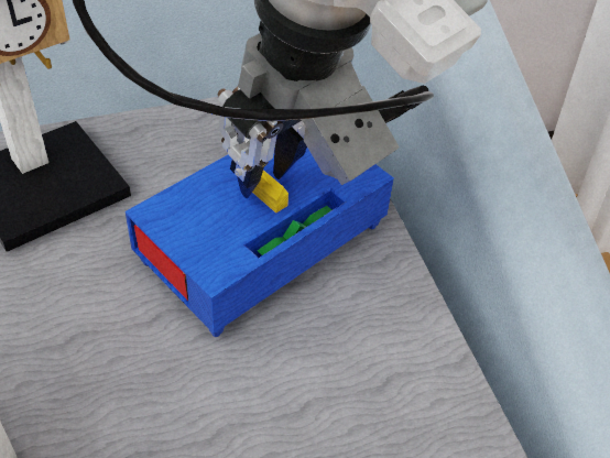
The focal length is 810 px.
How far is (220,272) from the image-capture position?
56.8 cm

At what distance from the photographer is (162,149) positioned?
73.6 centimetres

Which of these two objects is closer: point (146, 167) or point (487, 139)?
point (487, 139)

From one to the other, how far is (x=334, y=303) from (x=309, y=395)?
8.4 cm

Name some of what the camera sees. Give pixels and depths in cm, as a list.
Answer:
- clock stand (32, 162): 68.6 cm

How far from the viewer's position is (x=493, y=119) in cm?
65.9

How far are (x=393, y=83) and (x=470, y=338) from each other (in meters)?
0.25

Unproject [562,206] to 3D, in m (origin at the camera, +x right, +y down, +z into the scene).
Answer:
(0.205, -0.018, 0.636)

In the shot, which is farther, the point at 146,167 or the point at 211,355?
the point at 146,167

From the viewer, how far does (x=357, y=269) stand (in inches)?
25.77

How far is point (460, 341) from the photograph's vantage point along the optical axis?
0.61 meters

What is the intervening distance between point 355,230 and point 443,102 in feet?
0.45

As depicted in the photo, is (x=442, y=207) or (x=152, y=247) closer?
(x=152, y=247)

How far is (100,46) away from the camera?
1.276 feet

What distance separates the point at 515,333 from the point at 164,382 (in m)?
0.27

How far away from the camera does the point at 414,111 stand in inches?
28.93

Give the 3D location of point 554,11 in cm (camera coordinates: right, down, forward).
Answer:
(40.6, -35.4, 129.2)

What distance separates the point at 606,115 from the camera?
1376 millimetres
